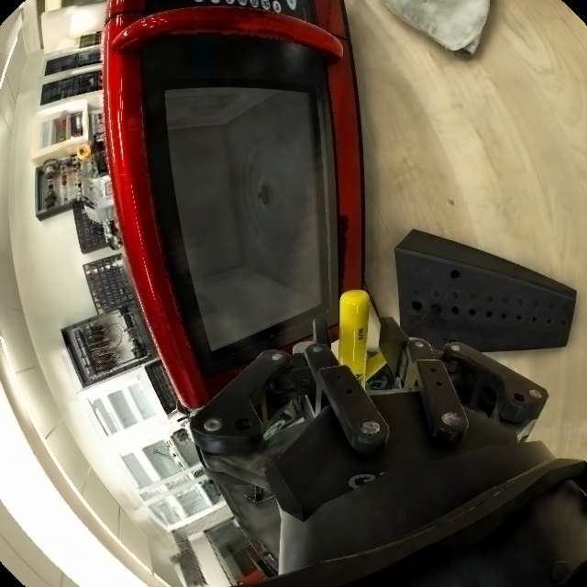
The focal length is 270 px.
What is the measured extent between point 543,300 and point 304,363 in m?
0.229

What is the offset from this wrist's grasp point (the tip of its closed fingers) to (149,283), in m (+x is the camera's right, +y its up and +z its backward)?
(-0.153, 0.031, -0.030)

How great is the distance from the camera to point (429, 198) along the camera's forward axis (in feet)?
0.867

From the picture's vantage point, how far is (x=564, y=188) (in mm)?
141

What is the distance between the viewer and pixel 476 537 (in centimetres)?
1.5

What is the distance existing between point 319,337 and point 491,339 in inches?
8.13

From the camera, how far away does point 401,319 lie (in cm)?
29.5

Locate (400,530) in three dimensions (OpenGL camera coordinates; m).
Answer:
(0.016, -0.036, -0.028)

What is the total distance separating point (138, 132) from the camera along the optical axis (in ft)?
0.507

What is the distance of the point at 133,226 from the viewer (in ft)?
0.585

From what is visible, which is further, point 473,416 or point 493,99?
point 493,99

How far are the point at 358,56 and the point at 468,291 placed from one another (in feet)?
1.024

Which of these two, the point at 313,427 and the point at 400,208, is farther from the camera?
the point at 400,208

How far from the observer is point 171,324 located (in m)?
0.219

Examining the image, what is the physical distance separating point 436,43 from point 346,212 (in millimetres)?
227

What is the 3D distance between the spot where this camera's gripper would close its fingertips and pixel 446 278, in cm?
14.1

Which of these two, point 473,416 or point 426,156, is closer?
point 473,416

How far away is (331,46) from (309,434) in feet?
0.949

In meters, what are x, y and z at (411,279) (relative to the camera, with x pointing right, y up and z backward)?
(0.124, 0.015, -0.271)

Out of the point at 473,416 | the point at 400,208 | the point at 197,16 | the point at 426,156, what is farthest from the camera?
the point at 400,208

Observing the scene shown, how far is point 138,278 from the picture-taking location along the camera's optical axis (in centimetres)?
19.6

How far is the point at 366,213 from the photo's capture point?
345 mm

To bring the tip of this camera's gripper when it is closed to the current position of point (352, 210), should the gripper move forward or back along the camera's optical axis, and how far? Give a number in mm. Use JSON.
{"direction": "forward", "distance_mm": 130}

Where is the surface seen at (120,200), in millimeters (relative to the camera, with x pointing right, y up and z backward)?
(-130, 70, -169)

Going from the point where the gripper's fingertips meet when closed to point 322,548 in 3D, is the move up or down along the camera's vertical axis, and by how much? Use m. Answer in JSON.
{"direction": "down", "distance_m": 0.020}

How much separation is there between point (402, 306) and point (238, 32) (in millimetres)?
306

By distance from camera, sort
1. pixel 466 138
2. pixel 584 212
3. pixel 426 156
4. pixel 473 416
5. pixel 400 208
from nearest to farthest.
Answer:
pixel 473 416, pixel 584 212, pixel 466 138, pixel 426 156, pixel 400 208
